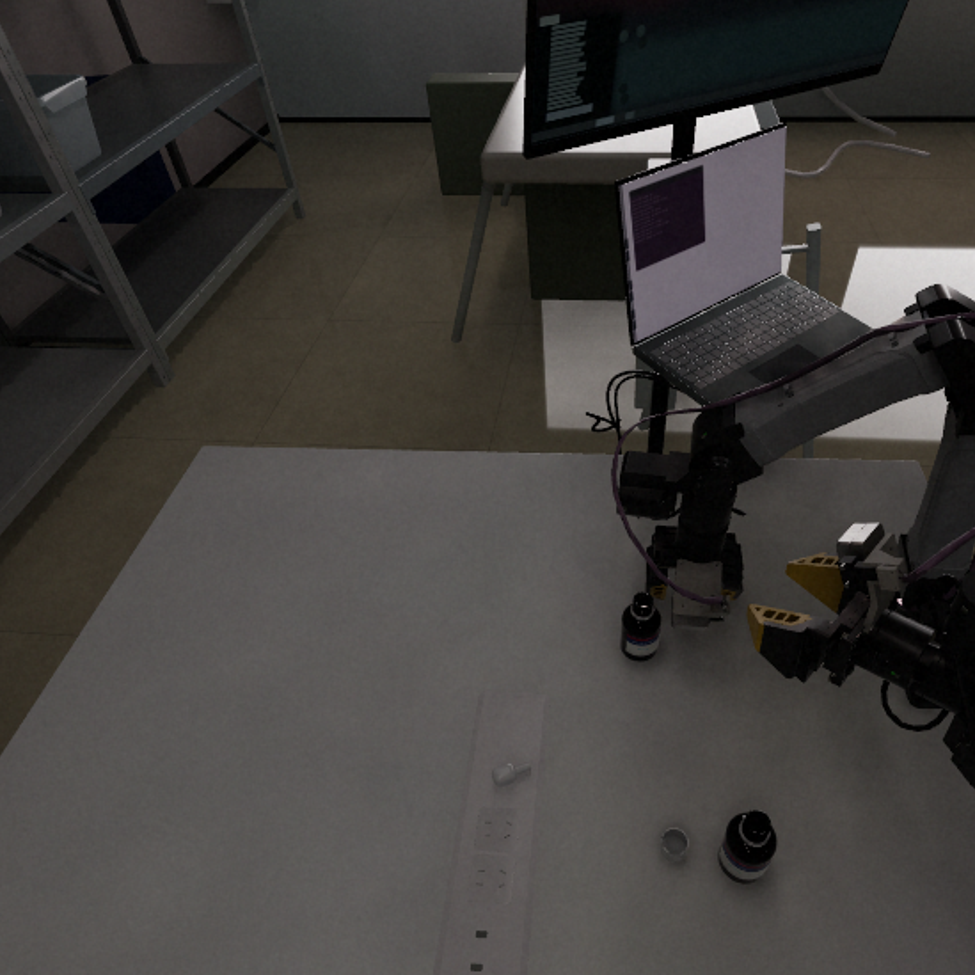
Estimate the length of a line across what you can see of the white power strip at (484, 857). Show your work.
Actual size ≈ 8.5 cm
Edges: (453, 855), (536, 862)
Size in the image = √((536 − 453)² + (862 − 855)²) = 83 px
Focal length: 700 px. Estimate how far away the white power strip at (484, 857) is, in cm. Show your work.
Depth = focal length × actual size / size in the image = 700 × 8.5 / 83 = 71.7 cm
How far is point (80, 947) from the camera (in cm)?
66.2
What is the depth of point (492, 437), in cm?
233.9
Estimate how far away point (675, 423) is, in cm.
236.7
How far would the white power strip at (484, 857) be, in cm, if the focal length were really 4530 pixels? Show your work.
Depth = focal length × actual size / size in the image = 4530 × 8.5 / 83 = 463.9 cm
